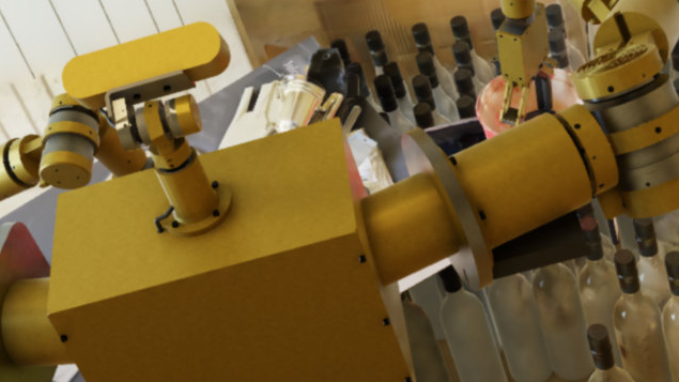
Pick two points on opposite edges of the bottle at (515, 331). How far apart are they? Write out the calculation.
Real span ≈ 7.1 cm
Edges: (499, 336), (541, 325)
Span in pixels = √((541 - 499)² + (336 - 325)²) = 43 px
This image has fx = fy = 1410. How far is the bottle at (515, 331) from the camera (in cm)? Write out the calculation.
Depth = focal length · real span / span in pixels = 1410 · 7.1 / 43 = 232.8 cm
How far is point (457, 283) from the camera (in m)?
2.227
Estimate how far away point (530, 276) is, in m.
2.358
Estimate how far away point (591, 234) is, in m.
2.170
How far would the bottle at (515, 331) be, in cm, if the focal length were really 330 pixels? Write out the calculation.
Depth = focal length · real span / span in pixels = 330 · 7.1 / 43 = 54.5 cm
